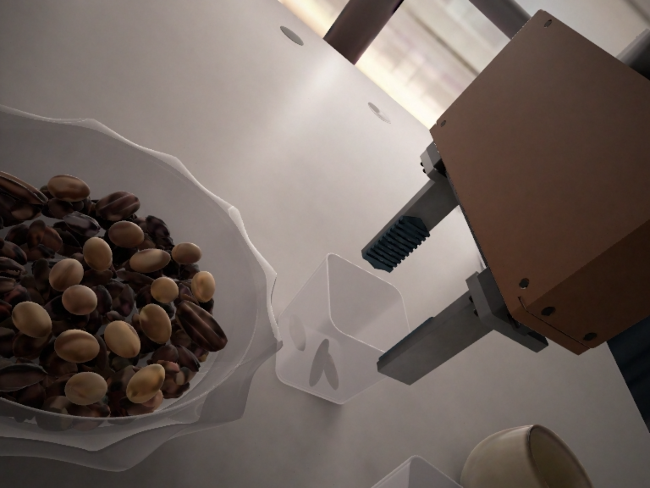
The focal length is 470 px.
range the beige nut near x=186, y=255 to the dark brown elongated pod near x=199, y=328: 4.3cm
the beige nut near x=186, y=255 depth value: 25.4cm
depth reading for the dark brown elongated pod near x=199, y=328: 23.4cm
the point at x=375, y=87 distance from lens: 93.5cm
sensor-to-plastic cup near x=337, y=342 distance: 25.7cm
distance between the plastic cup near x=337, y=342 and the point at x=319, y=407: 6.2cm
closer: the point at x=628, y=299 or the point at x=319, y=407: the point at x=628, y=299
